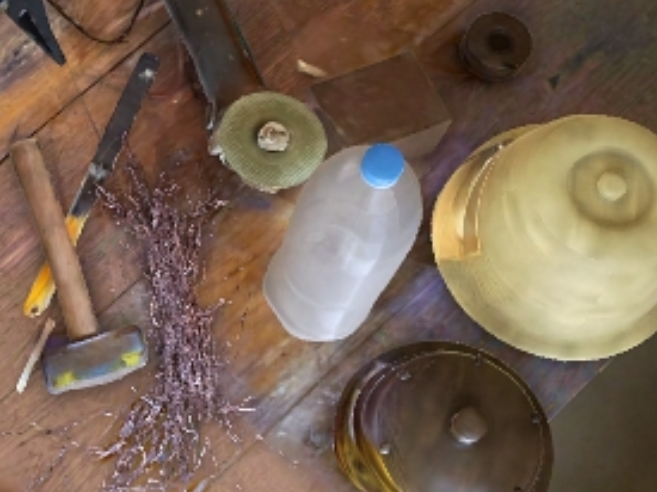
The camera is separated from the hammer at [58, 366] by 1.148 m.
Measured in 3D, the distance from the hammer at [58, 366] to the point at [500, 63] is 0.563 m.
Measured point to point, the point at [533, 156] and the point at [185, 10] are 0.382 m apart.
